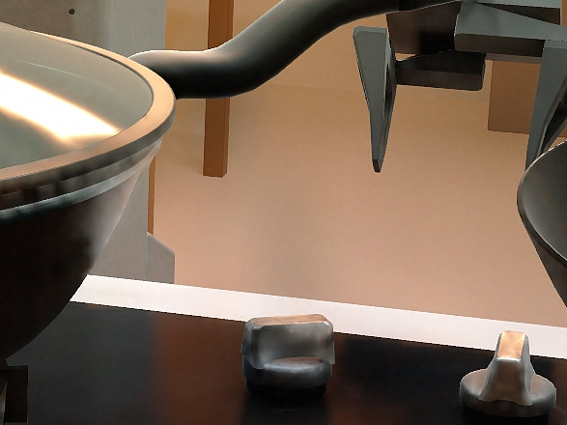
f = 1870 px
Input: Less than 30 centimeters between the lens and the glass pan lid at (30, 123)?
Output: no
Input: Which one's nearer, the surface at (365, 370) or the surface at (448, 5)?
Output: the surface at (365, 370)
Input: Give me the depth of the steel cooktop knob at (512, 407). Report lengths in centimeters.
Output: 77.0 centimeters
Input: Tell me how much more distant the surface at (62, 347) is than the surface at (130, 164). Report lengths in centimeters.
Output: 22.7 centimeters
